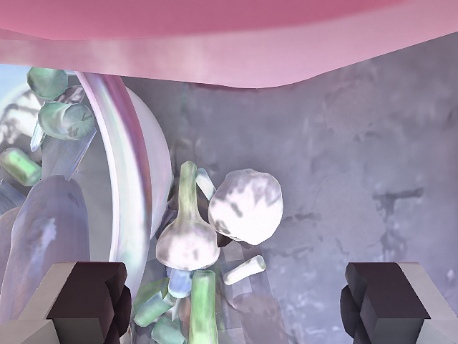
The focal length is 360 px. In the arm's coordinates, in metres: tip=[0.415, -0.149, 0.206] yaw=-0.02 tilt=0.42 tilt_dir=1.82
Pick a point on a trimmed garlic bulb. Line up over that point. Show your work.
Trimmed garlic bulb: pixel (252, 193)
Spot straight below the gripper: (258, 195)
Error right in the picture ≈ -0.003 m
Error up in the picture ≈ 0.001 m
Picture right, in the arm's axes = (cos(yaw), sin(yaw)) = (cos(-0.02), sin(-0.02)) = (1.000, -0.020)
Picture up, in the arm's axes = (-sin(yaw), cos(yaw)) = (0.020, 1.000)
Move = error right × picture right + error up × picture up = -0.003 × (1.000, -0.020) + 0.001 × (0.020, 1.000) = (-0.003, 0.001) m
Goal = tip + move = (0.415, -0.149) + (-0.003, 0.001) = (0.412, -0.148) m
Length of the move = √((-0.003)² + 0.001²) = 0.003 m
Lined up before moving (within 0.02 m)? 0.003 < 0.02, so yes
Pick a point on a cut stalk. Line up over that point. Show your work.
Cut stalk: pixel (81, 120)
Spot straight below the gripper: (258, 195)
Error right in the picture ≈ -0.089 m
Error up in the picture ≈ 0.044 m
Picture right, in the arm's axes = (cos(yaw), sin(yaw)) = (cos(-0.02), sin(-0.02)) = (1.000, -0.020)
Picture up, in the arm's axes = (-sin(yaw), cos(yaw)) = (0.020, 1.000)
Move = error right × picture right + error up × picture up = -0.089 × (1.000, -0.020) + 0.044 × (0.020, 1.000) = (-0.088, 0.046) m
Goal = tip + move = (0.415, -0.149) + (-0.088, 0.046) = (0.327, -0.103) m
Length of the move = √((-0.088)² + 0.046²) = 0.099 m
Lined up before moving (within 0.02 m)? 0.099 ≥ 0.02, so no
